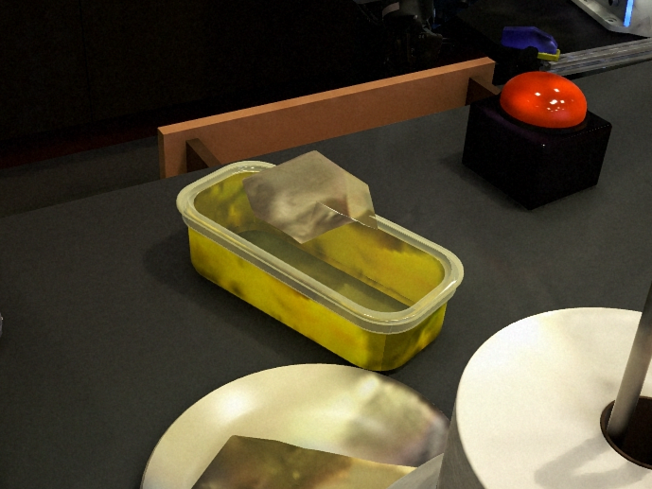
the red button at (531, 160) depth estimate: 89.9 cm
pixel (312, 407) minus the paper towel holder at (622, 413) depth: 30.0 cm
pixel (273, 482) camera range: 61.1 cm
nearest pick (pixel (303, 26), pixel (451, 73)): pixel (451, 73)
camera-to-pixel (423, 228) distance: 89.5 cm
